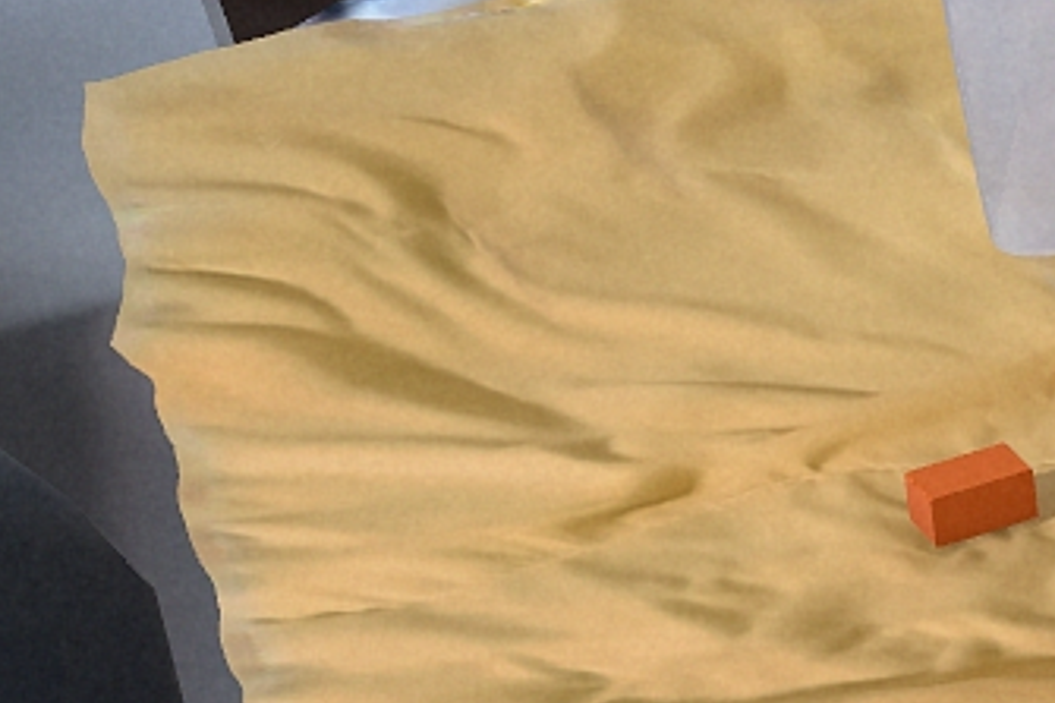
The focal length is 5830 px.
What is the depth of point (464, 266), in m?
1.867
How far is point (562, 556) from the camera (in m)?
1.716
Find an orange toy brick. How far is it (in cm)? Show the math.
Position in the image: (980, 509)
Edge pixels: (910, 513), (1032, 476)
Size in pixels = √((1032 − 910)² + (513 − 476)²) = 127 px
True size ≈ 3.7 cm
Depth = focal length × true size / size in pixels = 5830 × 3.7 / 127 = 169.9 cm
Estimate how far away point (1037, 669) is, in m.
1.627
